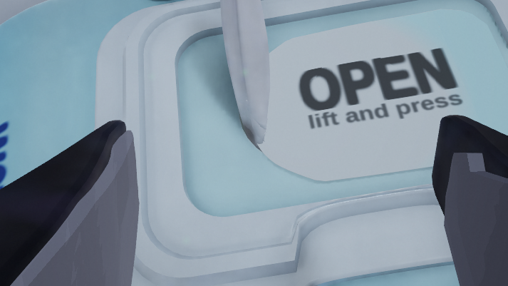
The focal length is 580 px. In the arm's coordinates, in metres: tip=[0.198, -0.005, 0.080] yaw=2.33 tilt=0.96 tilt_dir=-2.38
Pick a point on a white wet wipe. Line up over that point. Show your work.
White wet wipe: pixel (246, 7)
Going straight down, the gripper lands at: (266, 245)
Offset right in the image: about -0.004 m
Offset up in the image: about 0.040 m
Image right, in the arm's axes = (cos(yaw), sin(yaw)) = (cos(2.33), sin(2.33)) = (-0.688, 0.725)
Image up, in the arm's axes = (-sin(yaw), cos(yaw)) = (-0.725, -0.688)
Move = offset right * image right + offset up * image up = -0.004 * (-0.688, 0.725) + 0.040 * (-0.725, -0.688) = (-0.026, -0.030) m
Goal = tip + move = (0.198, -0.005) + (-0.026, -0.030) = (0.172, -0.035) m
Length of the move = sqrt((-0.026)^2 + (-0.030)^2) = 0.040 m
Already lined up (within 0.02 m)? 0.040 >= 0.02, so no
